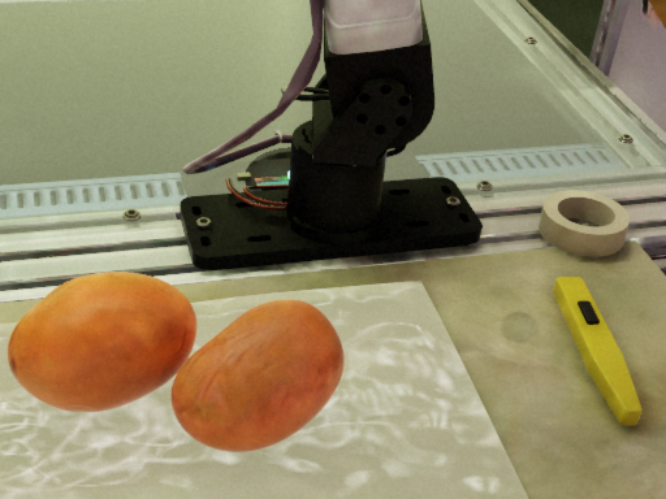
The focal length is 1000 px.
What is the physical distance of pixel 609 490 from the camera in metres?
0.521

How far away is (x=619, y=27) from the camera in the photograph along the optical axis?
2.979ft

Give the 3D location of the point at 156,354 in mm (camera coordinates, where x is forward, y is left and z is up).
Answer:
(496, 87, -52)

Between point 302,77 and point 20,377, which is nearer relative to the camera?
point 20,377

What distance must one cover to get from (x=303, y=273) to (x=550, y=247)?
18.0 centimetres

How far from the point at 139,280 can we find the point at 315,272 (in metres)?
0.162

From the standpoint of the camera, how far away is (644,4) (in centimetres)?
87.3

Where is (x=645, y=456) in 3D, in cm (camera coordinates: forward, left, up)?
(54.3, -16.9, -11.2)

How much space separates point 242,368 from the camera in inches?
19.21

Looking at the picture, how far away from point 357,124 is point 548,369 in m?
0.184

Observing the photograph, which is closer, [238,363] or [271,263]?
[238,363]

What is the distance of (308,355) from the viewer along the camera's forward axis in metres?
0.499

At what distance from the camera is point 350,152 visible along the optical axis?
2.003ft

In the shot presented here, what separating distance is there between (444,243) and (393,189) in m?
0.062

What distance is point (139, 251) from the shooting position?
0.655m

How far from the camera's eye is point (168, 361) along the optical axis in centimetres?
50.6

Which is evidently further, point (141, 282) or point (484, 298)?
point (484, 298)
